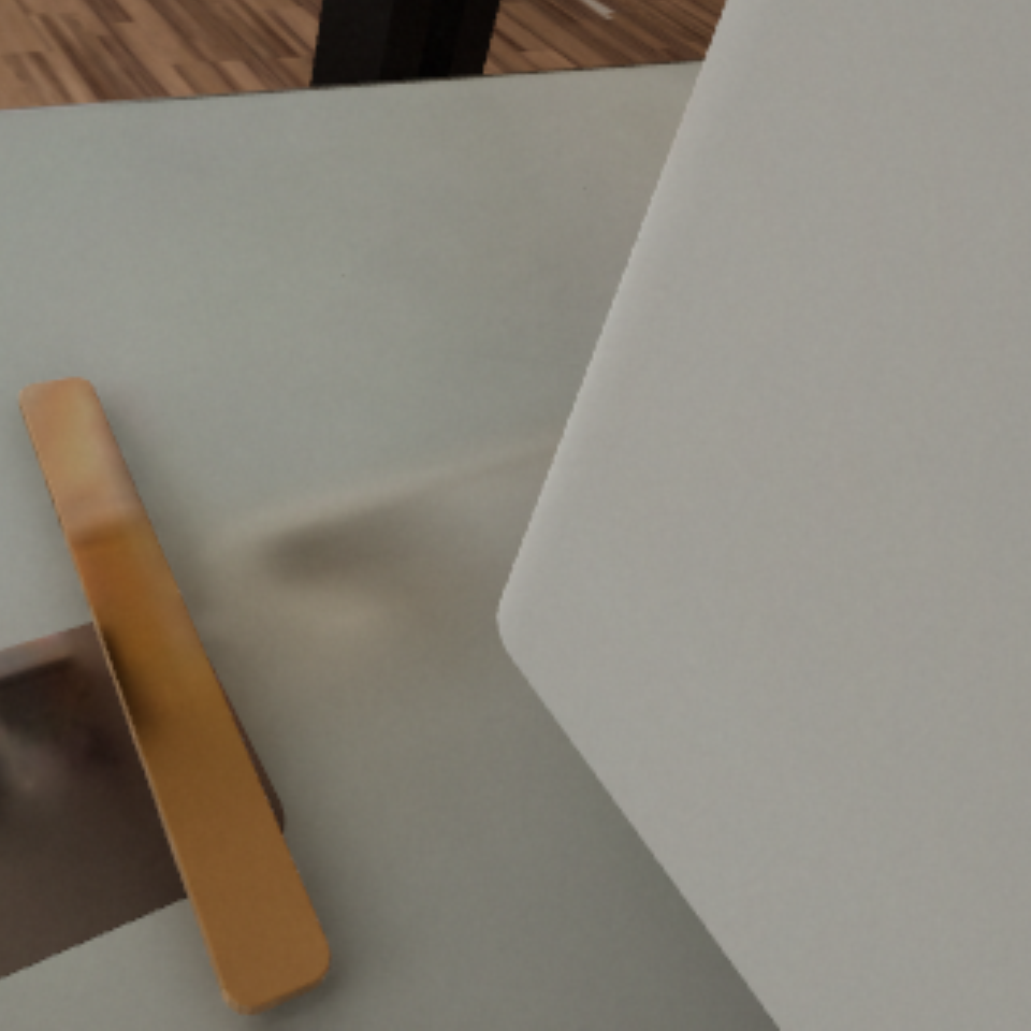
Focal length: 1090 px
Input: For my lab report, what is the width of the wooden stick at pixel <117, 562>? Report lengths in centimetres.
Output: 1.2 centimeters
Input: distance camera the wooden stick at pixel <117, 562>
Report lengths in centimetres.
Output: 14.7 centimeters
